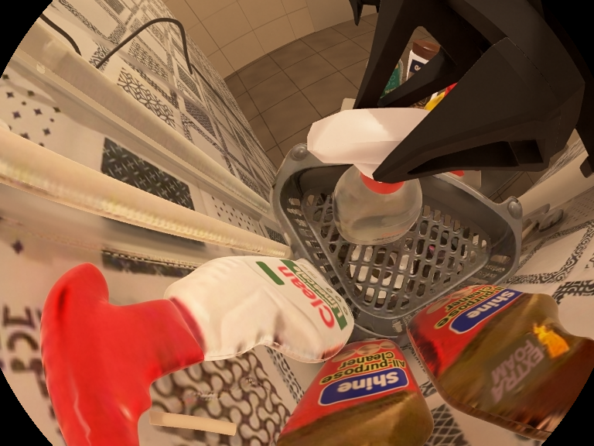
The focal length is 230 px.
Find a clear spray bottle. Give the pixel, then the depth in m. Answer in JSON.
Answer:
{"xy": [373, 217], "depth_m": 0.160}

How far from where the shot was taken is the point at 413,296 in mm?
272

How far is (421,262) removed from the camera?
279mm

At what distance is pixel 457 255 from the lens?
0.870ft

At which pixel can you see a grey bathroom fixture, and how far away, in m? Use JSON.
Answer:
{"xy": [554, 215], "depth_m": 0.197}

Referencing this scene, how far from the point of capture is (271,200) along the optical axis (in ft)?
0.980

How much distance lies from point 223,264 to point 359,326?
0.582ft

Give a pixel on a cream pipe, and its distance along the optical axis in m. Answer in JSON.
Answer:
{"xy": [120, 205], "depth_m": 0.080}

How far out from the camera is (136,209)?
8.9cm

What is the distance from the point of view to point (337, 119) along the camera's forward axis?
0.312ft

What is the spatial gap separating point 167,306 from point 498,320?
158mm

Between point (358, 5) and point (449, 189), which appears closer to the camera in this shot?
point (449, 189)

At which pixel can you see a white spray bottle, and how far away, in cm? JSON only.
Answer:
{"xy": [258, 309], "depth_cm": 10.6}

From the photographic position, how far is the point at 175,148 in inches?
6.98

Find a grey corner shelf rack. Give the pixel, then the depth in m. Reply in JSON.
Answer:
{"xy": [459, 197], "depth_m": 0.252}

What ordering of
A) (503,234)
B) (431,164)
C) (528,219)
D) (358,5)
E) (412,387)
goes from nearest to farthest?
(431,164) → (412,387) → (503,234) → (528,219) → (358,5)

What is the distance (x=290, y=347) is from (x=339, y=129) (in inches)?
4.41

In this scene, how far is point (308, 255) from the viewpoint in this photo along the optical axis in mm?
264

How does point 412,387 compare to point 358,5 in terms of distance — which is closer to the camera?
point 412,387

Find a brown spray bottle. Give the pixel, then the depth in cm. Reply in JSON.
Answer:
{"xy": [506, 361], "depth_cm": 5.3}

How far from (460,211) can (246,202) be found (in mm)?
320

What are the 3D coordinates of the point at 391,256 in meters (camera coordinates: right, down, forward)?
(0.138, 0.049, 0.311)

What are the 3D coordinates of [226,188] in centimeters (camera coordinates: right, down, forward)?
(-8.8, -4.3, 27.3)
